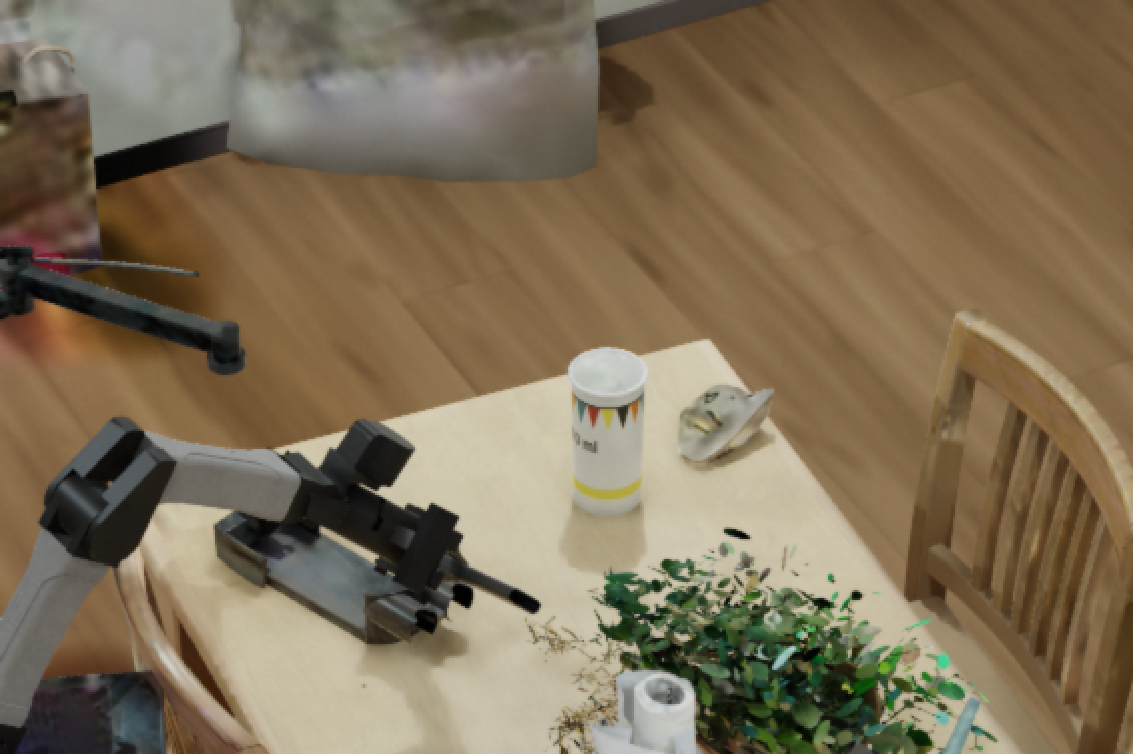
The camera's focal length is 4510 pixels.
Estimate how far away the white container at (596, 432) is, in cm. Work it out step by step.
Real size: about 19.3 cm
Edge pixels: (607, 347), (607, 515)
Size in pixels = 515 - 347 = 168 px
Depth = focal length * real size / size in pixels = 4510 * 19.3 / 168 = 518.1 cm
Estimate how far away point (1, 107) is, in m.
6.502
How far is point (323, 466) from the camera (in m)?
4.678
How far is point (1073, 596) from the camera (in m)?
5.196
